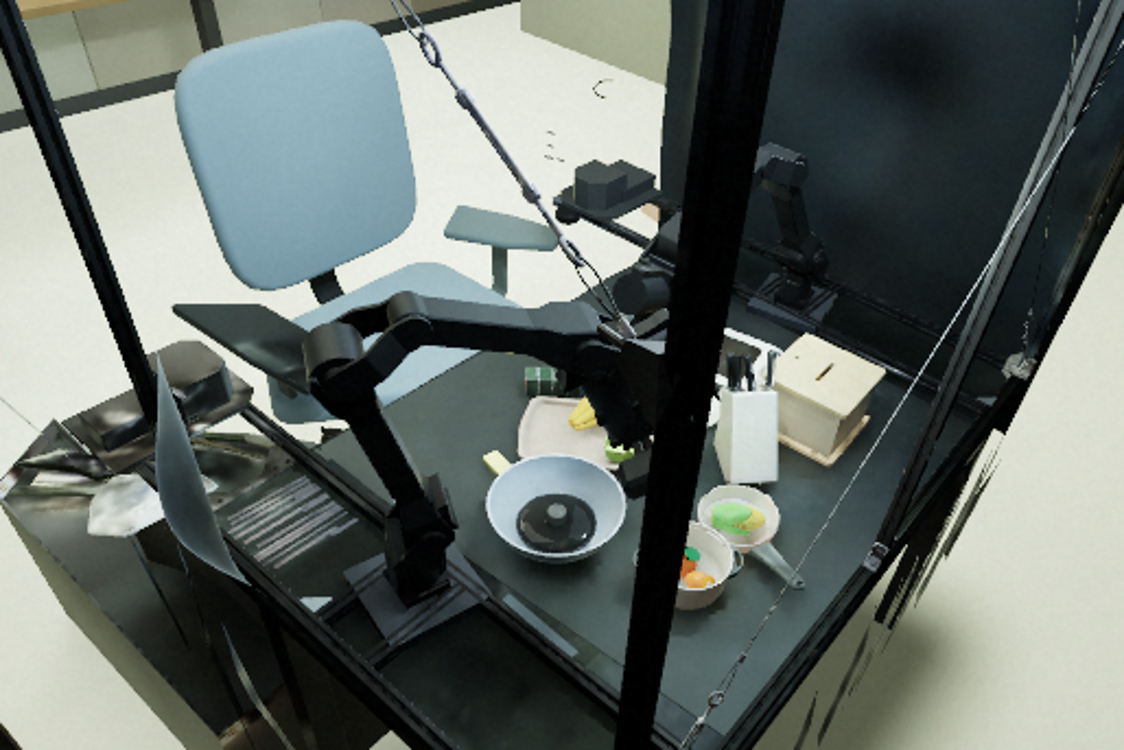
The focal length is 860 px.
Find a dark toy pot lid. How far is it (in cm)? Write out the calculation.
Location: (565, 521)
Opposite edges: (516, 522), (596, 522)
Span in pixels = 596 − 516 = 80 px
True span ≈ 11.2 cm
Distance = focal length × true span ÷ span in pixels = 860 × 11.2 ÷ 80 = 120.4 cm
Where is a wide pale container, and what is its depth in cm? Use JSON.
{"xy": [558, 475], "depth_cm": 126.2}
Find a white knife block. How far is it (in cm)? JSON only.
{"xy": [742, 460], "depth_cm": 127.7}
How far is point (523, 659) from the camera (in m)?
1.058
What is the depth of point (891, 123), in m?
1.638
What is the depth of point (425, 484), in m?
0.996
